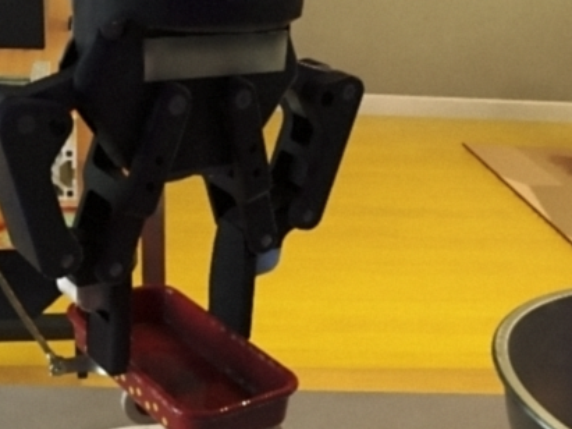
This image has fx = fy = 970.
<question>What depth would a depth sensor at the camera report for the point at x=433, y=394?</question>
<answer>~504 mm.</answer>
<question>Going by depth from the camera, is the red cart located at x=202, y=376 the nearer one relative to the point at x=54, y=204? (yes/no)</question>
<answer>No.</answer>
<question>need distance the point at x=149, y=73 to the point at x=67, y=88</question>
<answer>~25 mm.</answer>
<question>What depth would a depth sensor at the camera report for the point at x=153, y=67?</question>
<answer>~304 mm.</answer>
